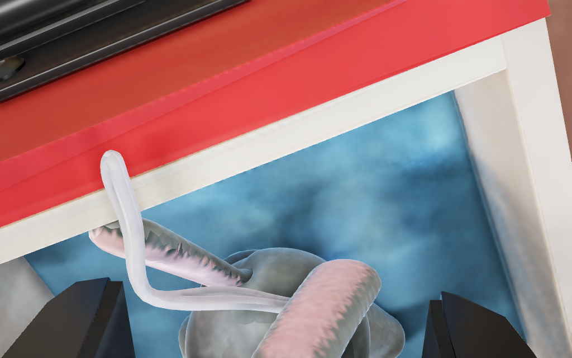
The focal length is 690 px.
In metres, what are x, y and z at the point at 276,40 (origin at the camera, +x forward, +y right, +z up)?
(0.085, -0.001, 0.017)

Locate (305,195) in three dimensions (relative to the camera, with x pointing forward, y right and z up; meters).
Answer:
(0.151, 0.004, -0.004)

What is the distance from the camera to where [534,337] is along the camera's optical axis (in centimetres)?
15.9

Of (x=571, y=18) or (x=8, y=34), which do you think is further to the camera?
(x=571, y=18)

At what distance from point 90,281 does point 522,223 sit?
7.4 cm

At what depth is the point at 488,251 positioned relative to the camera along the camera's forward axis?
16.1 cm

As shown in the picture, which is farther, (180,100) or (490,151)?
(490,151)

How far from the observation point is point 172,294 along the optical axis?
9.6 cm

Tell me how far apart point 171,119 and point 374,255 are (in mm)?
83

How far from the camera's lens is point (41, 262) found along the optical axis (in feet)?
0.509

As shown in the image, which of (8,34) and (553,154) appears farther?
(8,34)

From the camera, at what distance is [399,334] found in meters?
0.161

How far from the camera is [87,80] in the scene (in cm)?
10.0

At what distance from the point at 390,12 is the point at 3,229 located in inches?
2.31

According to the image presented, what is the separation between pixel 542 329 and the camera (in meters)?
0.141

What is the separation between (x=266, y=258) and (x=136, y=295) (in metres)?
0.055

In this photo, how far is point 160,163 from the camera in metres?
0.090
